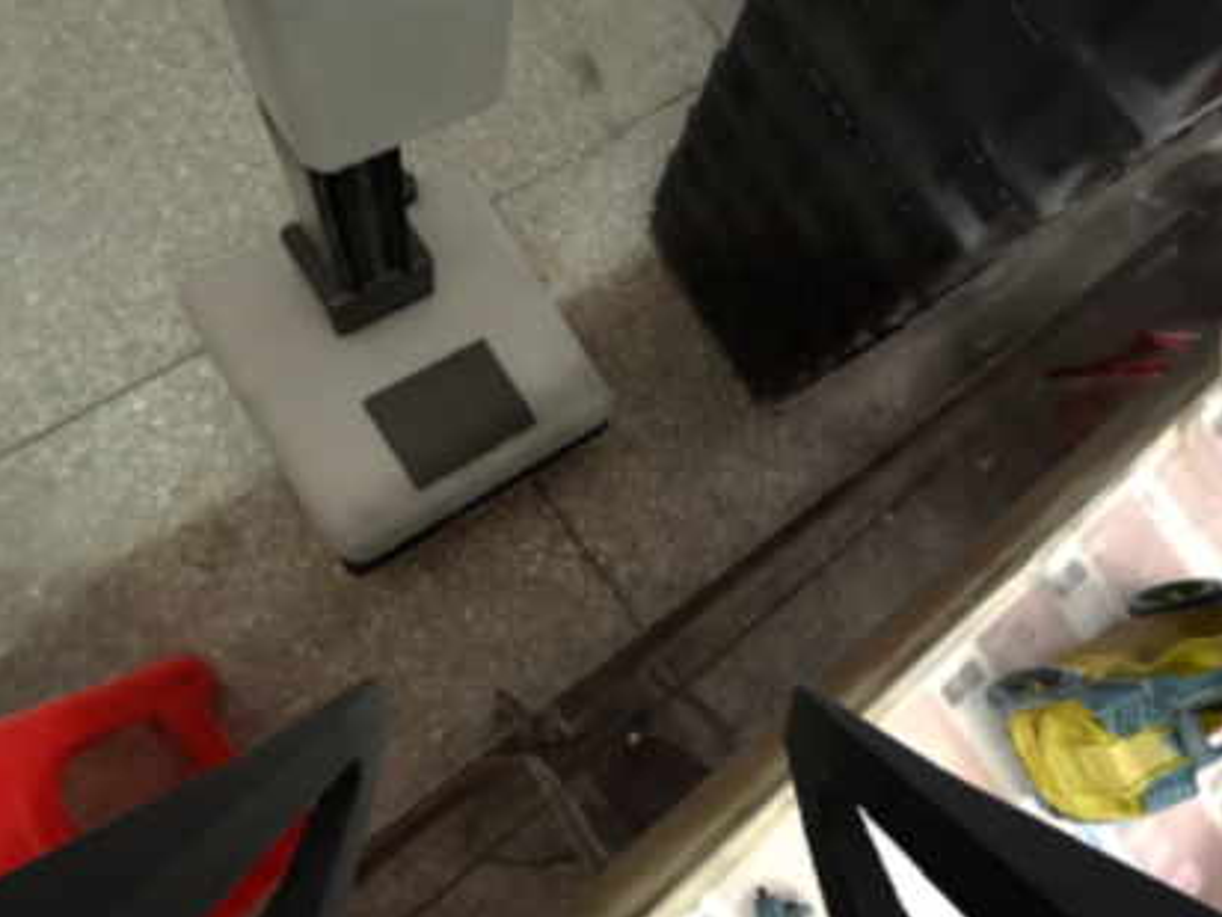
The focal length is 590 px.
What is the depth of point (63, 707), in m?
0.615
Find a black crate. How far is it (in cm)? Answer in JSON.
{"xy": [799, 135], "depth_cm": 77.7}
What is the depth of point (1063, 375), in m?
1.297
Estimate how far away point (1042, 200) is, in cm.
60.2
